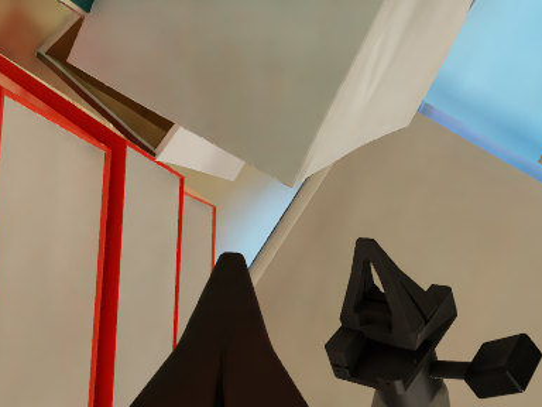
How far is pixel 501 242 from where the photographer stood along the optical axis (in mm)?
1019

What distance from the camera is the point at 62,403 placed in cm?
35.3

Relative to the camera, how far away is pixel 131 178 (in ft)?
1.643

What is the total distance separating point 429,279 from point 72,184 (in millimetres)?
771

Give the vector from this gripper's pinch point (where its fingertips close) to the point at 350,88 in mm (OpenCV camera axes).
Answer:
(41, -62, 119)

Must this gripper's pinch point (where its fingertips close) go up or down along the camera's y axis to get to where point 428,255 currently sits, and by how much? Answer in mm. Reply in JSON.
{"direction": "down", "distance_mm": 70}

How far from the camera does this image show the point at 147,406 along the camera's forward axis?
88 mm

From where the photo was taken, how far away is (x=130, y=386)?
18.77 inches

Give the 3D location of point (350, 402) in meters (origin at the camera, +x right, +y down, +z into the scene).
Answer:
(0.131, 0.325, 1.026)

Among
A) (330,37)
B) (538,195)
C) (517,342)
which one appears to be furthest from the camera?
(538,195)

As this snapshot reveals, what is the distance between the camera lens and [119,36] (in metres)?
0.276

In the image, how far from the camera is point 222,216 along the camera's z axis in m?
1.130

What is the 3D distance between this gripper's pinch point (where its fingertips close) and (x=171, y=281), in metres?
0.356

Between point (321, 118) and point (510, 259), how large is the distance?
2.816ft

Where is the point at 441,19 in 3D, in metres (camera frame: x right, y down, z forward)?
(0.108, -0.117, 0.397)

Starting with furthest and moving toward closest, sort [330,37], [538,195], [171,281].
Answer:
1. [538,195]
2. [171,281]
3. [330,37]

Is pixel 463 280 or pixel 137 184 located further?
pixel 463 280

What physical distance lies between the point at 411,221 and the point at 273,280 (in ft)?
0.832

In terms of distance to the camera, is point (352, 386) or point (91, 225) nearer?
point (91, 225)

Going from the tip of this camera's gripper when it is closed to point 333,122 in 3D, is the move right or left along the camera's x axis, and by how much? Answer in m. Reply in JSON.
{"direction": "right", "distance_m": 0.035}

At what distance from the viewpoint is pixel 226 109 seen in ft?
0.860

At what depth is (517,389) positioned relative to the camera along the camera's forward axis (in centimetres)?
42.8

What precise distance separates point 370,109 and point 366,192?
2.377 feet

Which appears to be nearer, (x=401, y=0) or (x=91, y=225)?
(x=401, y=0)

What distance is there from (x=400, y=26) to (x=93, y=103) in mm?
243

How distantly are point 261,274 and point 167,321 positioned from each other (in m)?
0.599

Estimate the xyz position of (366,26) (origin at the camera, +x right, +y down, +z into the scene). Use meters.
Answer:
(0.035, -0.066, 0.233)
